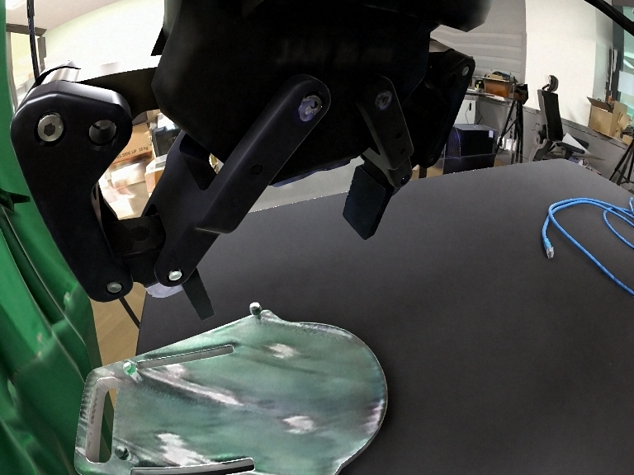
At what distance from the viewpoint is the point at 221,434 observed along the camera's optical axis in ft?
0.55

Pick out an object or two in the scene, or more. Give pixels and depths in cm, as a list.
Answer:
- blue cord (625, 288): 23.8 cm

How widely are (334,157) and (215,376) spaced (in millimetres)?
209

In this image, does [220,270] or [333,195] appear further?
[333,195]

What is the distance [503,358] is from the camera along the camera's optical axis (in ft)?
0.71

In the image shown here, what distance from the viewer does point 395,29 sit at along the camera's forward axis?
58mm

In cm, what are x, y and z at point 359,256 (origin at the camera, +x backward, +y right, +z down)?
(-37.1, 5.6, 2.4)

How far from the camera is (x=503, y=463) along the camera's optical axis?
13.5 centimetres

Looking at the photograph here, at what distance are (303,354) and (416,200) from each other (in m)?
0.37

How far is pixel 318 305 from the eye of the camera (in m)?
0.30

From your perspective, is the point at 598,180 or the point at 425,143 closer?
the point at 425,143

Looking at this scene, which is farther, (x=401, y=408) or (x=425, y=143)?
(x=401, y=408)

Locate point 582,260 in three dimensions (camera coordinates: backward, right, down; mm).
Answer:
(-310, 422, 36)

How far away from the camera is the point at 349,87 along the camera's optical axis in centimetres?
6.7

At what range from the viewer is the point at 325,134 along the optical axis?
75mm

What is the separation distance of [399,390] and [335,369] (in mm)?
59

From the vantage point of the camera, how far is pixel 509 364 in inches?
8.24
